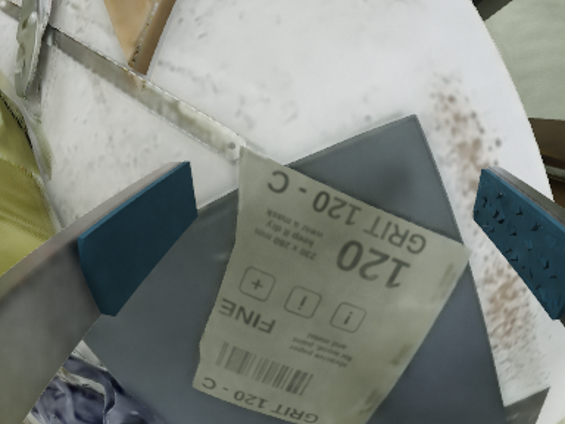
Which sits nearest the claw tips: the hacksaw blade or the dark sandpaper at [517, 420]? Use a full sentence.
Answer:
The fingertips lie closer to one of the hacksaw blade and the dark sandpaper at [517, 420]: the hacksaw blade.
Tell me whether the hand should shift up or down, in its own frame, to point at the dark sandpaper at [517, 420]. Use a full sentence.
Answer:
In the end effector's frame, the vertical direction toward the dark sandpaper at [517, 420] is down.
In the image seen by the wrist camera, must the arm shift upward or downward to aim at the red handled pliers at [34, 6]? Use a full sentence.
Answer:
From the wrist cam's viewpoint, getting the tool on the red handled pliers at [34, 6] means going up.
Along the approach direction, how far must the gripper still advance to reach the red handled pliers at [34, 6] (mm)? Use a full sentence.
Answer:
Moving straight along its axis, the tool tip reaches the level of the red handled pliers at [34, 6] after 53 mm.
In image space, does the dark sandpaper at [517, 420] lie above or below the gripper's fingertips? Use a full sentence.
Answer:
In the picture, the dark sandpaper at [517, 420] is below the gripper's fingertips.
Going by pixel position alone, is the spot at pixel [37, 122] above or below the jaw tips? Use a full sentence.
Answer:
The spot at pixel [37, 122] appears above the jaw tips in the picture.
